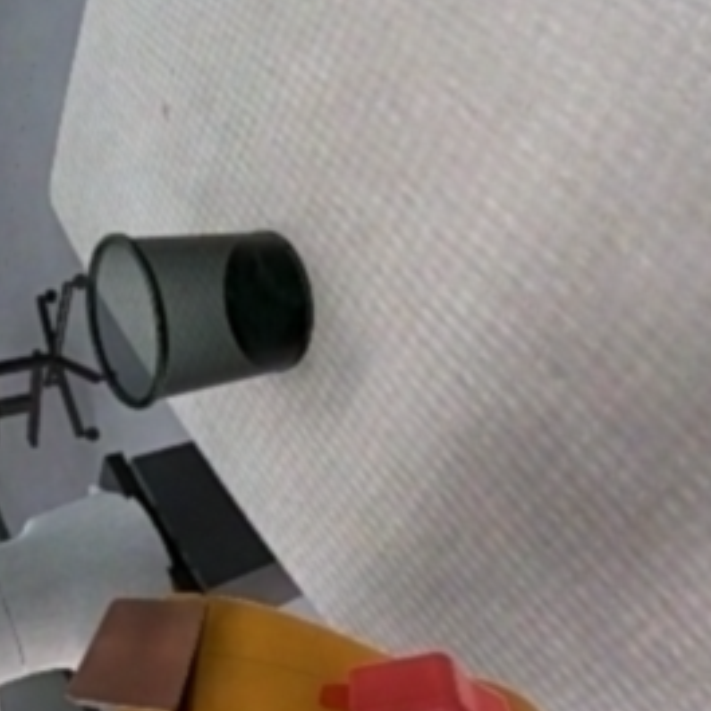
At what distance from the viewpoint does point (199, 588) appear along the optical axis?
21.16 inches

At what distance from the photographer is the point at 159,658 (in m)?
0.08

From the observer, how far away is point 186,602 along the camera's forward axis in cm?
9.3

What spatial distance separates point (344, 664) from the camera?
9.1 cm

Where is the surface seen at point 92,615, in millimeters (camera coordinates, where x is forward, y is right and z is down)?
(502, -207, 207)

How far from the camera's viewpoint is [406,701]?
80mm

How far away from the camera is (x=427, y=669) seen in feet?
0.28

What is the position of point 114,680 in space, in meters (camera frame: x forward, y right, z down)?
(0.075, -0.029, 0.039)

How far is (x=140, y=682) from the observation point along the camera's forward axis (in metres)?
0.07

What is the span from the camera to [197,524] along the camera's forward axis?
57.0 cm
